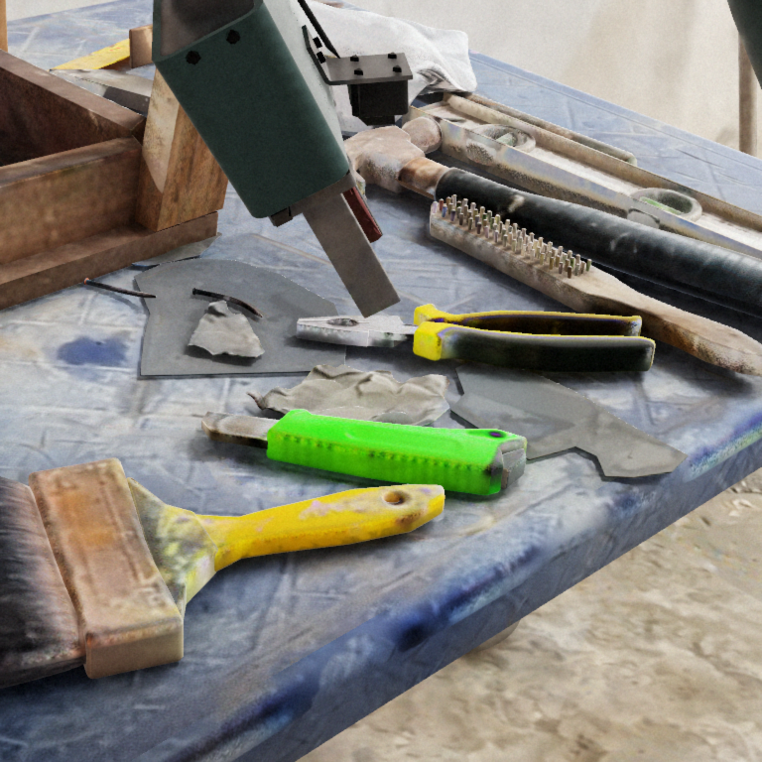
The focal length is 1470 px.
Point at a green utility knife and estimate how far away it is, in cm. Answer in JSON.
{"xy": [420, 461], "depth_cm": 68.5}
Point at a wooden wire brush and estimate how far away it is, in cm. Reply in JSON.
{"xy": [592, 285], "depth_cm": 85.4}
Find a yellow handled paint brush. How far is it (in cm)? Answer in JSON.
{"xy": [97, 584], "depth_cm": 58.3}
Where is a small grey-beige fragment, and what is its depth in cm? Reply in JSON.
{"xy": [234, 335], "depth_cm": 79.5}
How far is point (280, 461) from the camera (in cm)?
70.4
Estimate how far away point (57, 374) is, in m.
0.759
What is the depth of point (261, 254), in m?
0.893
